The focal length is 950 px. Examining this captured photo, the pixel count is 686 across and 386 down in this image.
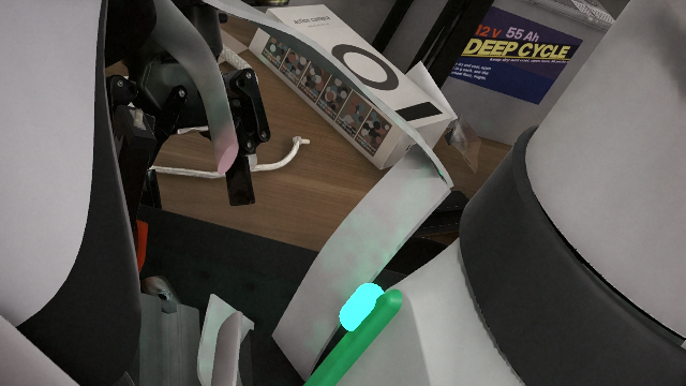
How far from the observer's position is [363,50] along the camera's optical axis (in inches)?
45.34

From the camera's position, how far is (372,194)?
36.2 cm

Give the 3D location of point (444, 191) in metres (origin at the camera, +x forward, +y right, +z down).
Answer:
(0.338, 0.036, -0.001)

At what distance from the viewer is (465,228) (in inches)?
12.06

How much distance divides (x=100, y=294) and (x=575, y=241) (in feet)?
0.429

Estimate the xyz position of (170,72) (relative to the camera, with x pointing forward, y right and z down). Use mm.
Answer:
(674, -122, -86)

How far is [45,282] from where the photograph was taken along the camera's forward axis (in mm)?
209

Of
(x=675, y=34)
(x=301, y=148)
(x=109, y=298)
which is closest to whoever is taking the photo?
(x=109, y=298)

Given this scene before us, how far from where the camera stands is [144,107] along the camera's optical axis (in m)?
0.672

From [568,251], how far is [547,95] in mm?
1004

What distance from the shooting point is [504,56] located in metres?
1.178

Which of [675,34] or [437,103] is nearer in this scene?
[675,34]

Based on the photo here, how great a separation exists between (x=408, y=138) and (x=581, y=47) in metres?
0.291

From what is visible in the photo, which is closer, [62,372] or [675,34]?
[62,372]

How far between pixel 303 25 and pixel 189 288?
0.701 meters

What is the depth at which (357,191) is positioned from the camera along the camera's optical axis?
101.3 centimetres

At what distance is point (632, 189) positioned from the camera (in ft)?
0.833
